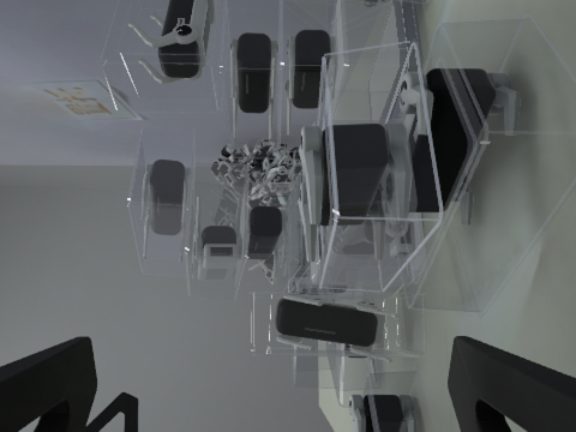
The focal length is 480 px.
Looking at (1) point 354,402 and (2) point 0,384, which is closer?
(2) point 0,384

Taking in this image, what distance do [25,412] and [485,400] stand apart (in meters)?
0.084

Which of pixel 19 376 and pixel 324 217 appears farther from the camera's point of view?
pixel 324 217

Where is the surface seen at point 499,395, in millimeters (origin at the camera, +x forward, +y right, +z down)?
(88, 39, 33)

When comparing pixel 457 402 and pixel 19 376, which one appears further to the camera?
pixel 457 402

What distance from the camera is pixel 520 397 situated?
0.082m

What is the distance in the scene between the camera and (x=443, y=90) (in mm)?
271

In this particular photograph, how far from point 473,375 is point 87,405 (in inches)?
3.28

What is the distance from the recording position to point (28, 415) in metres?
0.080

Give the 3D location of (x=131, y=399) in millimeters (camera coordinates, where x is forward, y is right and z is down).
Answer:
(378, -125, 146)

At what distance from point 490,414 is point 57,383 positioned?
86 mm

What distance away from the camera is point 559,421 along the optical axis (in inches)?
2.82

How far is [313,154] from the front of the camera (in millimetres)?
272

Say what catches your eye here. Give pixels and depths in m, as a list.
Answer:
- toy (372,328): 0.439 m

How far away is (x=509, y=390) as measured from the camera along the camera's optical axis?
3.35 inches

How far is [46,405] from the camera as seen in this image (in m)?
0.086

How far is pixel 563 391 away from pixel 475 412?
3.1 cm

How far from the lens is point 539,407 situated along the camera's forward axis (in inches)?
3.01
